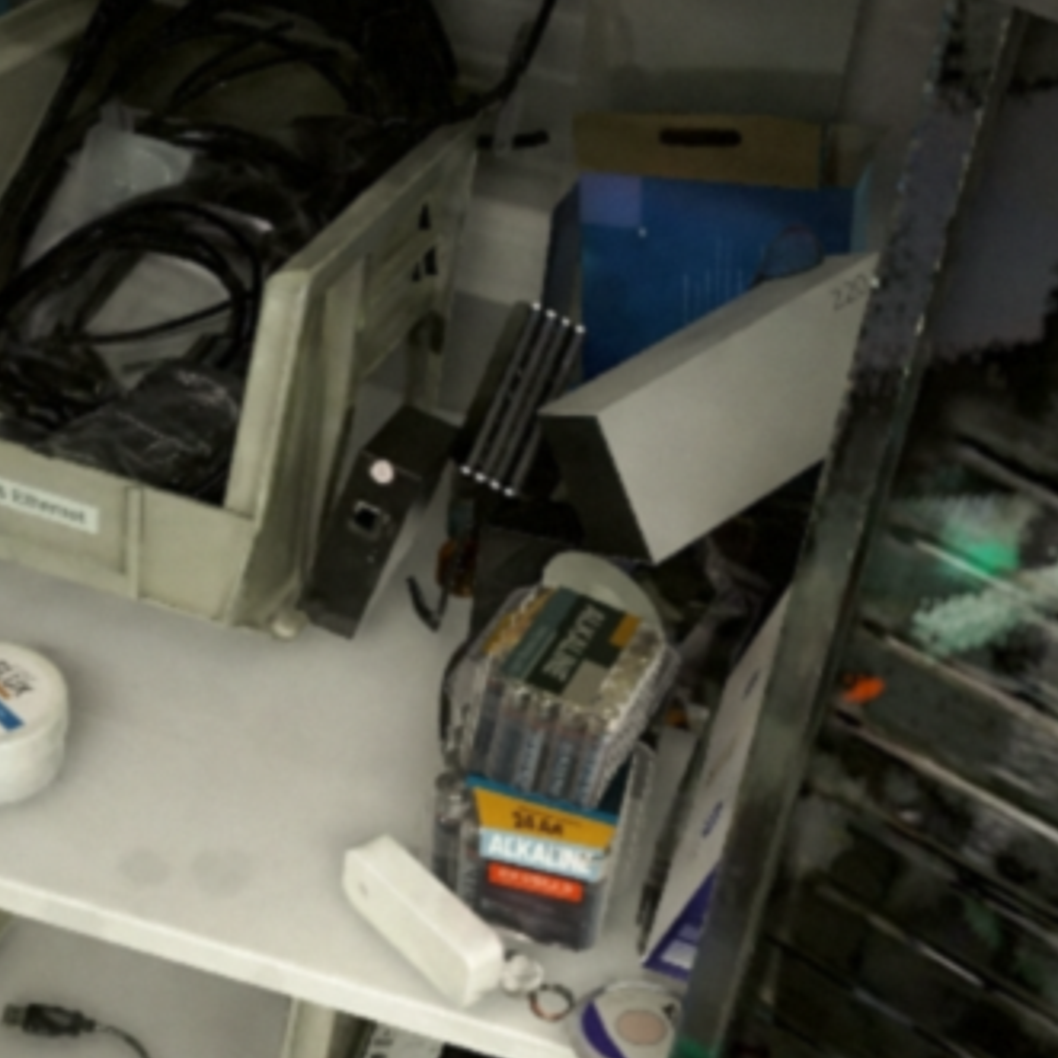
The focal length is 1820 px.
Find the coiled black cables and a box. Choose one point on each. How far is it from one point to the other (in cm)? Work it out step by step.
Coiled black cables: at (388, 43), depth ≈ 77.3 cm
Box: at (784, 381), depth ≈ 71.2 cm
Difference in the image plane ≈ 22.6 cm
Depth difference = 77.3 - 71.2 = 6.1 cm
Straight-line distance = √(difference in the image plane² + depth difference²) = √(22.6² + 6.1²) = 23.4 cm
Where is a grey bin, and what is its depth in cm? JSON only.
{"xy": [375, 330], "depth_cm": 77.8}
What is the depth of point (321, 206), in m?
0.732
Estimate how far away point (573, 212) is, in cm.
81.7
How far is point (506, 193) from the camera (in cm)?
84.6
